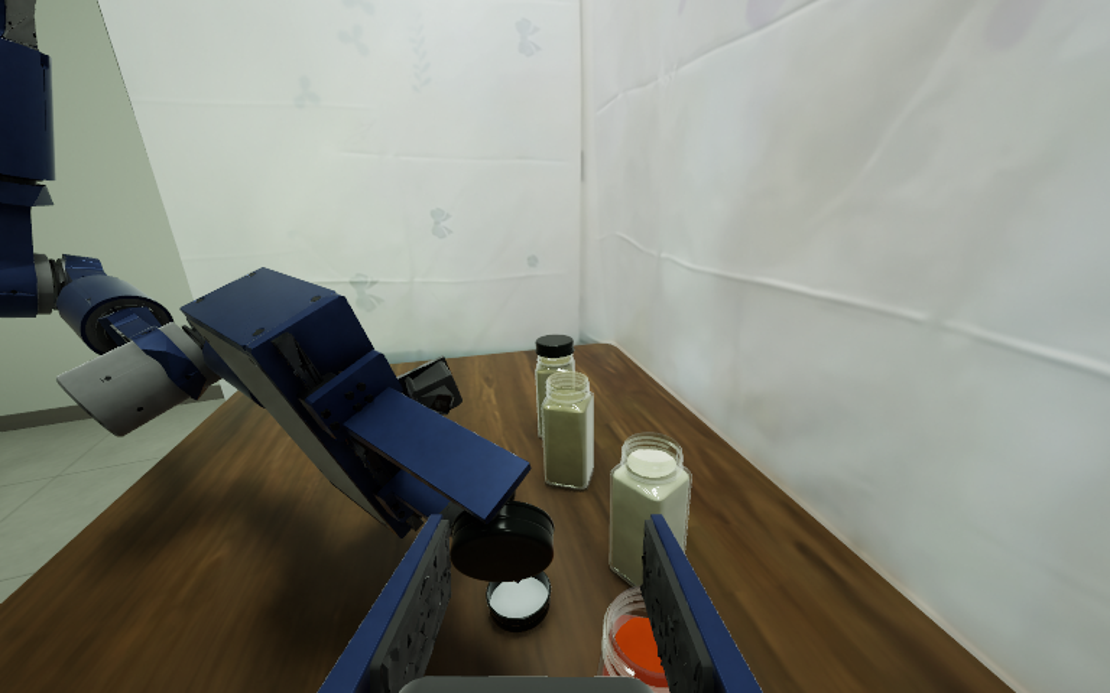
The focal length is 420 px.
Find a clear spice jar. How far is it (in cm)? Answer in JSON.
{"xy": [568, 397], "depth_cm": 34.9}
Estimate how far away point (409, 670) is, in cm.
9.2
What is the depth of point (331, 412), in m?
0.184
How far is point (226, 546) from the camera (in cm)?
32.7
